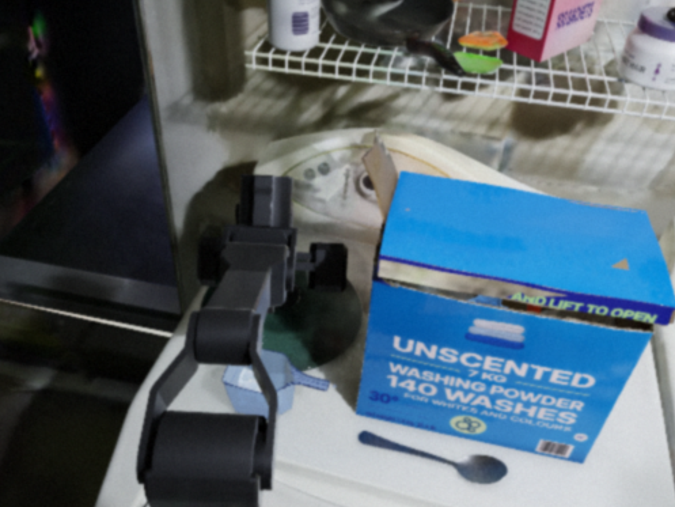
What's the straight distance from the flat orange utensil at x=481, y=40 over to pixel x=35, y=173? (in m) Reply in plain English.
It's about 1.925 m.

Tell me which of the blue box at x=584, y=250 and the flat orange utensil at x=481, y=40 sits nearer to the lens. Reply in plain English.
The blue box, by the look of it.

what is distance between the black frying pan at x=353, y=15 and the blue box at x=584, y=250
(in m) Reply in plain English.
Best guess: 0.583 m.

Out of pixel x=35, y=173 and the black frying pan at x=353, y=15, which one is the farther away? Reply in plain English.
Pixel x=35, y=173 sits farther back.

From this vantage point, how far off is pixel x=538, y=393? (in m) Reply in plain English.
About 0.719 m from the camera.

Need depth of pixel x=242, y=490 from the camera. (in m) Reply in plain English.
About 0.379 m from the camera.

